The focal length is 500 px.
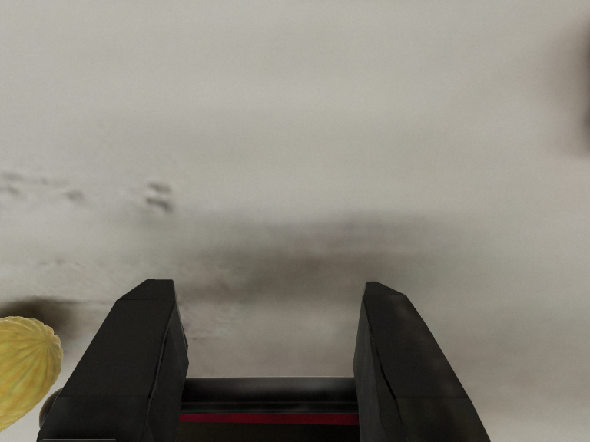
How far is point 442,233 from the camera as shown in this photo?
14.1cm

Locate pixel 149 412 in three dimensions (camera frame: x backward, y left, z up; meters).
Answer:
(-0.083, 0.025, -0.032)

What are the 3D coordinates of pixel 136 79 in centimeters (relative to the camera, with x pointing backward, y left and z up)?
(-11.0, 3.5, 3.1)

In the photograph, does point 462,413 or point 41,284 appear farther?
point 41,284

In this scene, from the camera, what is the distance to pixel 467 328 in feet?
0.553

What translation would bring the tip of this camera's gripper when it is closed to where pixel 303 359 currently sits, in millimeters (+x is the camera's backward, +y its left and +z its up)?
(-66, -9, -27)

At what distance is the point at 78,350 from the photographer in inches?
6.84

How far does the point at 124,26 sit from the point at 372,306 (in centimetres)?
7.7

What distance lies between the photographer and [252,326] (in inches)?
6.55

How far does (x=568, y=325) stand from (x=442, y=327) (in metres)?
0.042

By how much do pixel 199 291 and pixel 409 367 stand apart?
0.084 meters

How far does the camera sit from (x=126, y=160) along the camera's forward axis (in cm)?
12.3

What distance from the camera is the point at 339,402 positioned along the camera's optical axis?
0.374 ft

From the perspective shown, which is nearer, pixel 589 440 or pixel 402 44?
pixel 402 44

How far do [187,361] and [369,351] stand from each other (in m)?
0.044

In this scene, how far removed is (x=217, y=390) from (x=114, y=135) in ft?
0.214

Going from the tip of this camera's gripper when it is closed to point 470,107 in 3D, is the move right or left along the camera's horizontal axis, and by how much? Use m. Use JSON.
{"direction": "right", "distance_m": 0.046}

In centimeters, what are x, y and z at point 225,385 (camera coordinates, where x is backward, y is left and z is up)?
(-11.5, 1.6, -3.8)

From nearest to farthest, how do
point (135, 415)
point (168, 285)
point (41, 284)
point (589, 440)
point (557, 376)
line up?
point (135, 415) → point (168, 285) → point (41, 284) → point (557, 376) → point (589, 440)

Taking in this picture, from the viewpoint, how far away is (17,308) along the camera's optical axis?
159 millimetres

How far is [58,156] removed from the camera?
12.2 centimetres

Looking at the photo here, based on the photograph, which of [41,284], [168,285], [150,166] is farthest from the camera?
[41,284]

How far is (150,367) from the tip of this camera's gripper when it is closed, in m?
0.032

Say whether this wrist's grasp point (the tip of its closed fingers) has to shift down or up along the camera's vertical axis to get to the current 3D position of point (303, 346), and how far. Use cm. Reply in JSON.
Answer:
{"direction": "down", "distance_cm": 2.1}

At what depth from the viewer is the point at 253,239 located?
141 mm

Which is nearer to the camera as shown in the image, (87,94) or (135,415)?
(135,415)
